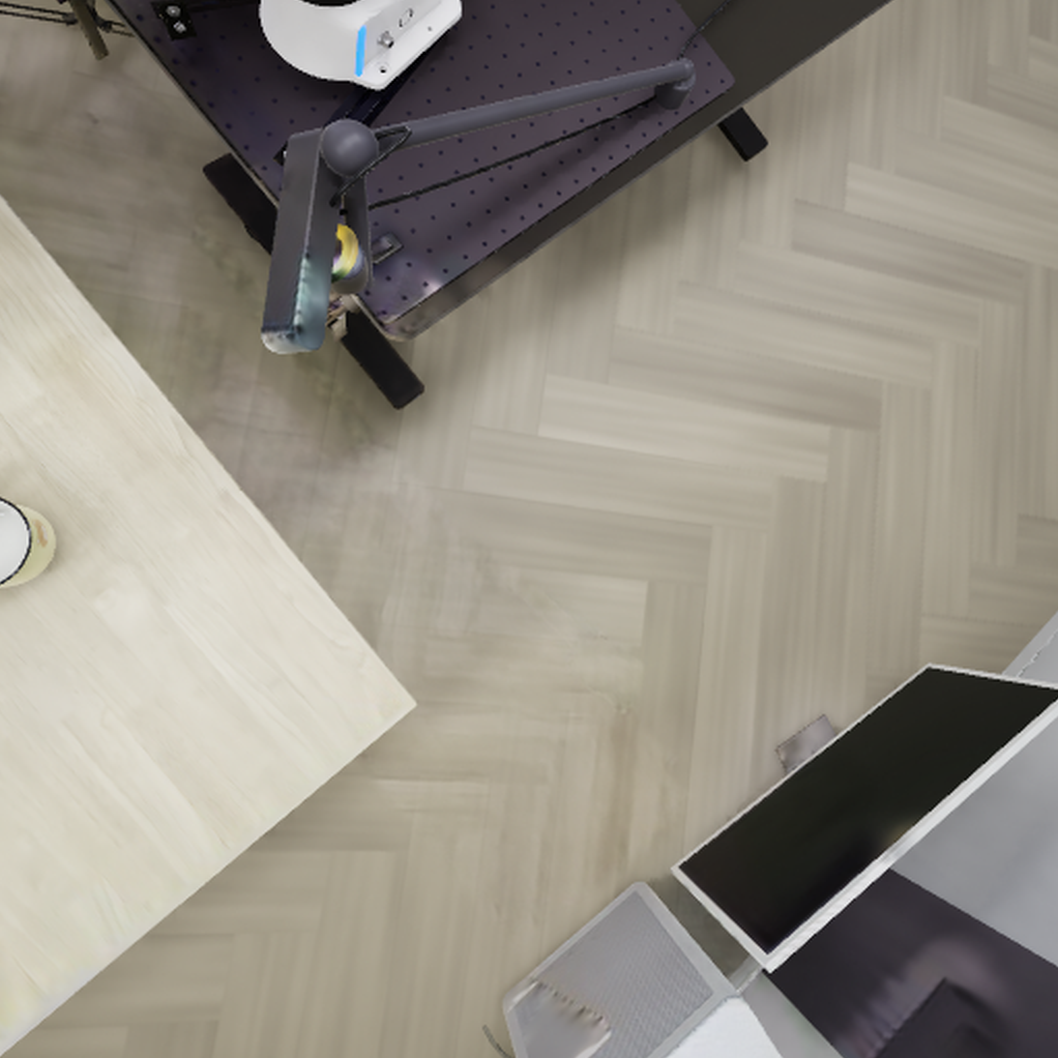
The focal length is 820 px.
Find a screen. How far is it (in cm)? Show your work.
Position in the image: (835, 791)
Endpoints: (713, 914), (983, 672)
Span in the image = sqrt((983 - 713)**2 + (914 - 672)**2) = 363 px
Actual span ~ 70.9 cm
Depth = focal length * actual span / span in the image = 820 * 70.9 / 363 = 160.2 cm
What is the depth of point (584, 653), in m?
1.744
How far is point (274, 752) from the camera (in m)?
0.927
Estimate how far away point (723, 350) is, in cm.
194.7
